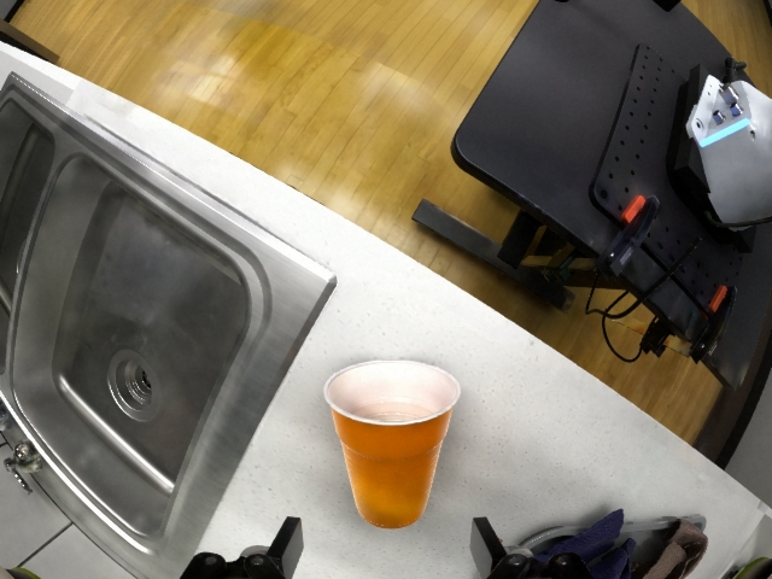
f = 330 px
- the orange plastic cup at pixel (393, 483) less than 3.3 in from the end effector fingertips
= yes
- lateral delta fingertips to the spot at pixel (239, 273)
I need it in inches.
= left 4.9
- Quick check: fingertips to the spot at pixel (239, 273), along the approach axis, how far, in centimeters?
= 10.0
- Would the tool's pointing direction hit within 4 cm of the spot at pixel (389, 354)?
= no
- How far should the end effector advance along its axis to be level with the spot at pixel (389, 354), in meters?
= 0.107
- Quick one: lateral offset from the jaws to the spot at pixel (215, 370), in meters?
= left 0.224
